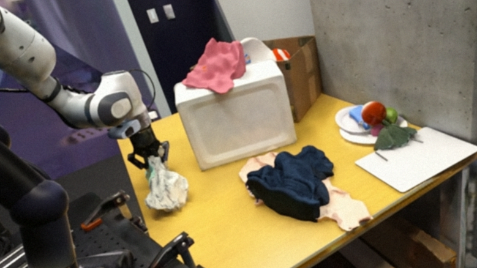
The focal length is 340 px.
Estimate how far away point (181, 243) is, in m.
0.591
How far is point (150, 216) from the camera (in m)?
1.044
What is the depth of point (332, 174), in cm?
101.9
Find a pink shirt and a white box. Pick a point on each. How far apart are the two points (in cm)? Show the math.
Pink shirt: at (218, 67), depth ≈ 114.1 cm
White box: at (222, 141), depth ≈ 119.2 cm
Gap in the image plane ≈ 25.0 cm
Depth gap = 119.2 - 114.1 = 5.1 cm
Straight-line distance = sqrt(gap in the image plane^2 + depth gap^2) = sqrt(25.0^2 + 5.1^2) = 25.5 cm
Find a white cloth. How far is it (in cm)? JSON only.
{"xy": [174, 188], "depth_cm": 103.5}
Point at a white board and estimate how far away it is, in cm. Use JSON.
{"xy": [411, 171], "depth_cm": 95.9}
